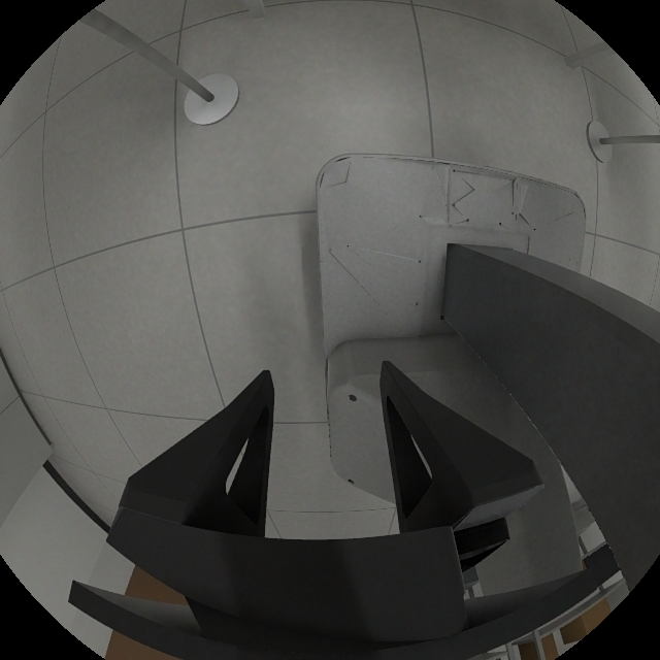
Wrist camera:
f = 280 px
Tell me the distance from the viewpoint to pixel (420, 79).
=> Approximately 42.1 centimeters.
Find which of pixel (628, 283) and pixel (87, 429) lies farther from the camera.
=> My answer is pixel (87, 429).
Distance, pixel (486, 336) to pixel (377, 367)?
=> 14.2 centimeters or so.
